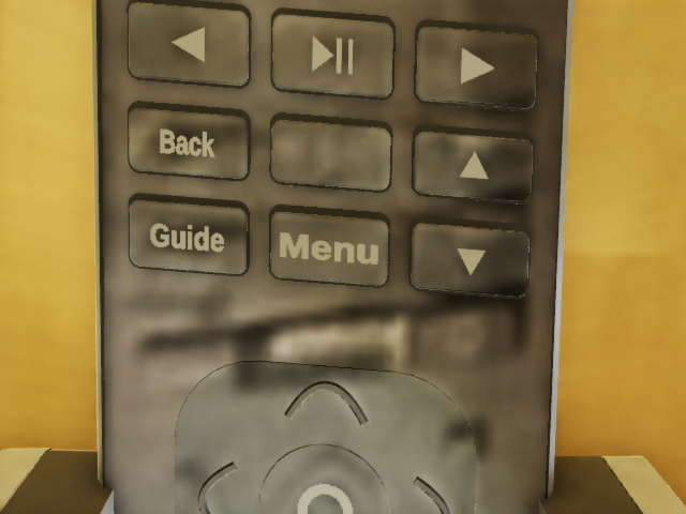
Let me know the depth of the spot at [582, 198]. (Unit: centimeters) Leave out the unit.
13.5
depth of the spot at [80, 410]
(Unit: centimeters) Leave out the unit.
12.2
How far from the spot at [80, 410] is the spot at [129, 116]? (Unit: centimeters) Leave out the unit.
6.8
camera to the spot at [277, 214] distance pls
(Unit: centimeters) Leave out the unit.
7.1
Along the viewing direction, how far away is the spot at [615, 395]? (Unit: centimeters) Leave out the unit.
12.3
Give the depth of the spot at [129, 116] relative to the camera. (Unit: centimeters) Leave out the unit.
7.1
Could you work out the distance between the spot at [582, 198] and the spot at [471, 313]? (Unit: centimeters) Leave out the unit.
7.1
